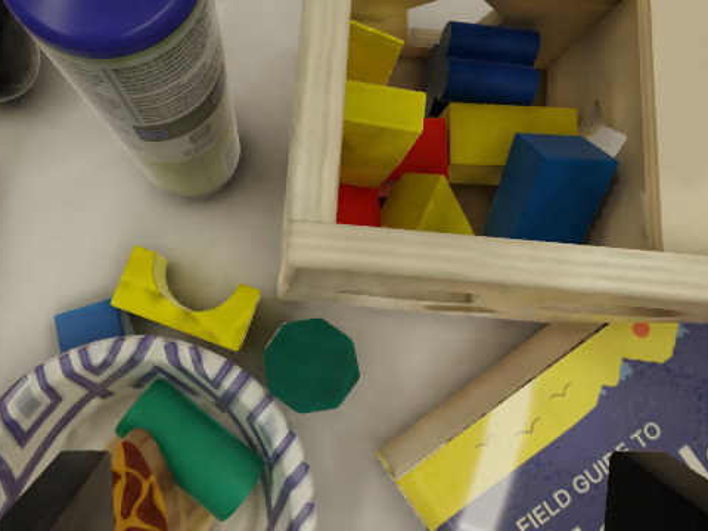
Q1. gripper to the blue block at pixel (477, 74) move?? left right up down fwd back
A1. right by 71 millimeters, up by 106 millimeters, forward by 135 millimeters

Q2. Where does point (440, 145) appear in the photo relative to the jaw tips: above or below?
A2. above

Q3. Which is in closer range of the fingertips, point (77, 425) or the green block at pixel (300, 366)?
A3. the green block at pixel (300, 366)

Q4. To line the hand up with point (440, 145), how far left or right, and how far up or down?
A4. right by 56 millimeters, up by 76 millimeters

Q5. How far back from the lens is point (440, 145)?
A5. 211 millimeters

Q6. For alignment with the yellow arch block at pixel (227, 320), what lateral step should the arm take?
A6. left by 37 millimeters

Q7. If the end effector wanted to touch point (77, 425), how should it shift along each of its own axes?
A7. left by 111 millimeters, down by 54 millimeters, forward by 137 millimeters

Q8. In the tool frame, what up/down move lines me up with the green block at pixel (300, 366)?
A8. down by 17 millimeters

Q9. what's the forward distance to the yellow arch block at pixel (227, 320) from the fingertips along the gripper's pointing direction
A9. 127 millimeters

